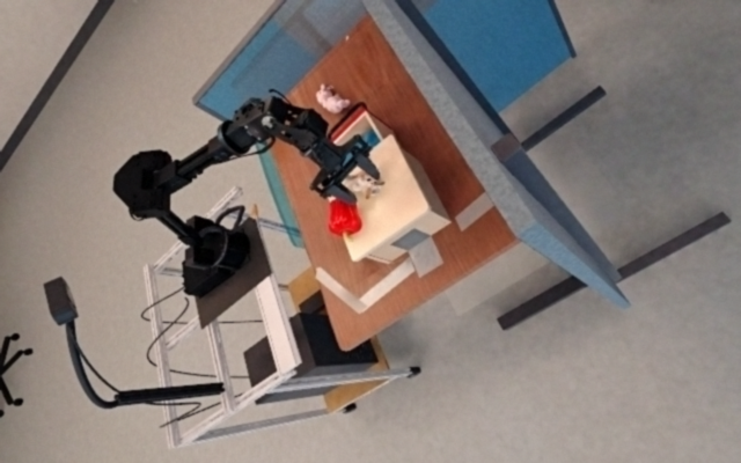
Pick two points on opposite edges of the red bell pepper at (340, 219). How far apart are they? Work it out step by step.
Actual size ~ 4.9 cm
Edges: (328, 219), (360, 219)
Apparent size = 360 - 328 = 32 px
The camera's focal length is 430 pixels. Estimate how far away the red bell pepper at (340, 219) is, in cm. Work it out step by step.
Depth = focal length * actual size / apparent size = 430 * 4.9 / 32 = 65.8 cm
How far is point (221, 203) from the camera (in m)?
1.108
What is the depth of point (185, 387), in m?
0.849
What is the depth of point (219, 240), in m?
0.906
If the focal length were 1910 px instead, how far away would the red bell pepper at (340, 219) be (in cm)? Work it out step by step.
Depth = focal length * actual size / apparent size = 1910 * 4.9 / 32 = 292.5 cm
